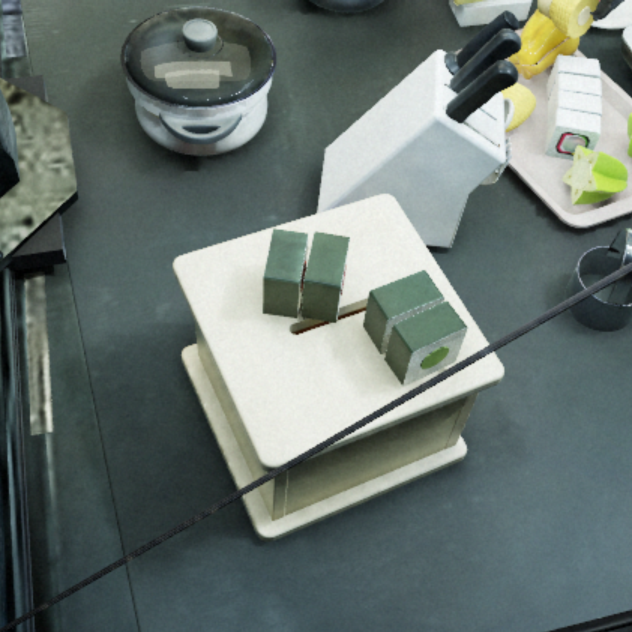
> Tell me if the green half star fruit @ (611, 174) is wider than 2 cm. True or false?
True
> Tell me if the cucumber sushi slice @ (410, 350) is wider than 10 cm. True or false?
False
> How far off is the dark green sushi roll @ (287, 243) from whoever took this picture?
49.7 cm.
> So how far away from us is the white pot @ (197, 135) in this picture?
Maybe 67.3 cm.
